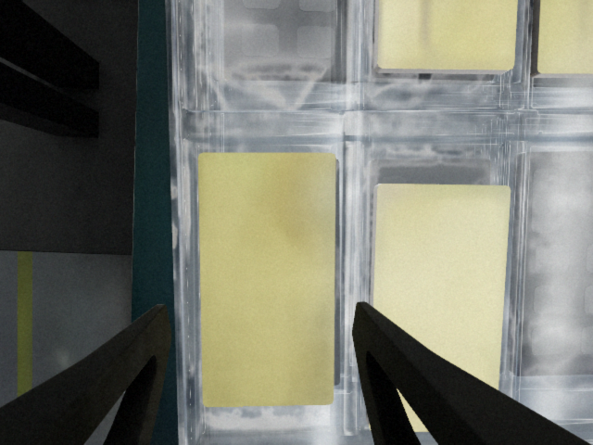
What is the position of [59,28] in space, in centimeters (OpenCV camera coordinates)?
(-45.6, -37.4, 62.1)

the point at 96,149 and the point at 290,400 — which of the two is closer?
the point at 290,400

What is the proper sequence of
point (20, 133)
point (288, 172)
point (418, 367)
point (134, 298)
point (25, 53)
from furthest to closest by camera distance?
point (20, 133)
point (25, 53)
point (134, 298)
point (288, 172)
point (418, 367)

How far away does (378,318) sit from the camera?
0.092 meters

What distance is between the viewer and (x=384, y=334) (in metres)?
0.083

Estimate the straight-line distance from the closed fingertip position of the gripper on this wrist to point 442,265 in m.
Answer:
0.078

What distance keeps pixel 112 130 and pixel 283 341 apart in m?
0.660

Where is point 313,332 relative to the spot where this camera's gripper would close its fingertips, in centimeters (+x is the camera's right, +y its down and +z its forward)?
(1.8, 1.4, 3.0)

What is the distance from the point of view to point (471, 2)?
0.435ft

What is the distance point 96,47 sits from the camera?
62.9 cm

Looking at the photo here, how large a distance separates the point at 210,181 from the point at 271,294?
0.167ft

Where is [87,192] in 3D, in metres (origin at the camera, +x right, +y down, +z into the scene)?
(-0.416, -0.060, 0.645)

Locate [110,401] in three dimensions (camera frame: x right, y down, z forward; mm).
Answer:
(-38, 37, 67)

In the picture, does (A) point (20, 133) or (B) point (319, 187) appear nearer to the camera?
(B) point (319, 187)

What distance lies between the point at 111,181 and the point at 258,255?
63.1cm

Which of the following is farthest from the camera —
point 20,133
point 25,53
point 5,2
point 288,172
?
point 20,133

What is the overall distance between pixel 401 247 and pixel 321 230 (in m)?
0.033

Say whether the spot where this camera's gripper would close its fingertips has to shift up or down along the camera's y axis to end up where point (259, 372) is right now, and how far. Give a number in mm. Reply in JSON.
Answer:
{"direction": "down", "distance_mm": 30}

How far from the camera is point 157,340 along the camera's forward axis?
9.3cm

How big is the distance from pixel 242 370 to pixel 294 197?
73 mm

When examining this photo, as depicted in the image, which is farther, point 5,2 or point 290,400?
point 5,2

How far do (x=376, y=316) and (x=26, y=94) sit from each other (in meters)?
0.565

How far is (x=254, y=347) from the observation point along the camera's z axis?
135 millimetres

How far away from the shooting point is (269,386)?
0.449 feet

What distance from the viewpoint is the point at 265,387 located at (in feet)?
0.448

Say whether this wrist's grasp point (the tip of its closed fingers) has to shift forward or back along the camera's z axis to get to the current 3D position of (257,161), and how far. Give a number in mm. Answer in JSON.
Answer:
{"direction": "forward", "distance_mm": 23}

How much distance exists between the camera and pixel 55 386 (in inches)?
2.30
